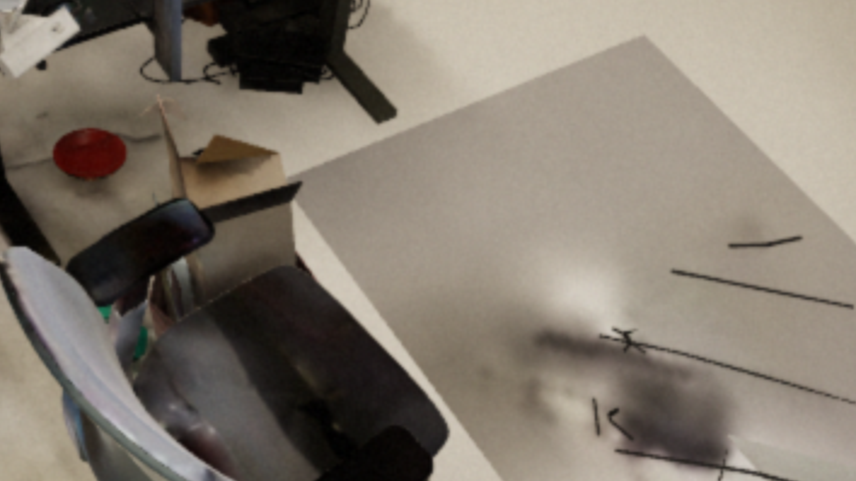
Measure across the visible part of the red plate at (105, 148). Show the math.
Real size ≈ 17.2 cm
Edge pixels: (53, 153), (125, 153)
Size in pixels = 125 - 53 = 72 px
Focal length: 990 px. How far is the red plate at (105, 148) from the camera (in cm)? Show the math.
Depth = focal length × real size / size in pixels = 990 × 17.2 / 72 = 236.5 cm
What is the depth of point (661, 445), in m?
2.40
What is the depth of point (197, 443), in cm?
163.9
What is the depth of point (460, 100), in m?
2.94
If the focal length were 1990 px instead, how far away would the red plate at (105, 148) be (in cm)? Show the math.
Depth = focal length × real size / size in pixels = 1990 × 17.2 / 72 = 475.4 cm
